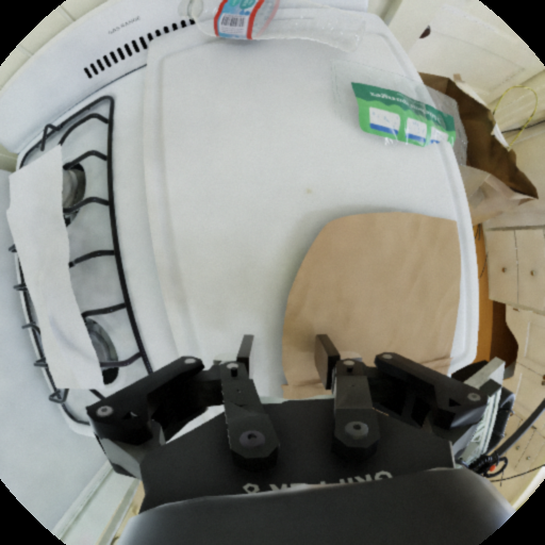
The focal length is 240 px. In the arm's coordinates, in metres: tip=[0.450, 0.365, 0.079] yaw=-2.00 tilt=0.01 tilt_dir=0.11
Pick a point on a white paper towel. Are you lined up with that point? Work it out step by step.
White paper towel: at (33, 249)
Going straight down, the gripper lands at: (284, 343)
Offset right in the image ≈ -0.299 m
Offset up in the image ≈ 0.076 m
Image right, in the arm's axes = (cos(yaw), sin(yaw)) = (cos(-2.00), sin(-2.00)) = (-0.416, -0.909)
Image up, in the arm's axes = (-sin(yaw), cos(yaw)) = (0.909, -0.416)
Move = offset right × image right + offset up × image up = -0.299 × (-0.416, -0.909) + 0.076 × (0.909, -0.416) = (0.193, 0.240) m
New position = tip + move = (0.450, 0.365) + (0.193, 0.240) = (0.643, 0.605) m
Distance to move = √(0.193² + 0.240²) = 0.308 m
Lined up (within 0.02 m)? 0.308 ≥ 0.02, so no
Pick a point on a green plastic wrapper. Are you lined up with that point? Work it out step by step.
Green plastic wrapper: at (359, 85)
Going straight down, the gripper lands at: (284, 343)
Offset right in the image ≈ 0.068 m
Offset up in the image ≈ 0.212 m
Image right, in the arm's axes = (cos(yaw), sin(yaw)) = (cos(-2.00), sin(-2.00)) = (-0.416, -0.909)
Image up, in the arm's axes = (-sin(yaw), cos(yaw)) = (0.909, -0.416)
Move = offset right × image right + offset up × image up = 0.068 × (-0.416, -0.909) + 0.212 × (0.909, -0.416) = (0.164, -0.150) m
New position = tip + move = (0.450, 0.365) + (0.164, -0.150) = (0.614, 0.215) m
Distance to move = √(0.164² + (-0.150)²) = 0.222 m
Lined up (within 0.02 m)? 0.222 ≥ 0.02, so no
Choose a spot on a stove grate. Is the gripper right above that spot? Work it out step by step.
Stove grate: at (73, 162)
Going straight down, the gripper lands at: (284, 343)
Offset right in the image ≈ -0.233 m
Offset up in the image ≈ 0.172 m
Image right, in the arm's axes = (cos(yaw), sin(yaw)) = (cos(-2.00), sin(-2.00)) = (-0.416, -0.909)
Image up, in the arm's axes = (-sin(yaw), cos(yaw)) = (0.909, -0.416)
Move = offset right × image right + offset up × image up = -0.233 × (-0.416, -0.909) + 0.172 × (0.909, -0.416) = (0.253, 0.140) m
New position = tip + move = (0.450, 0.365) + (0.253, 0.140) = (0.703, 0.505) m
Distance to move = √(0.253² + 0.140²) = 0.289 m
Lined up (within 0.02 m)? 0.289 ≥ 0.02, so no
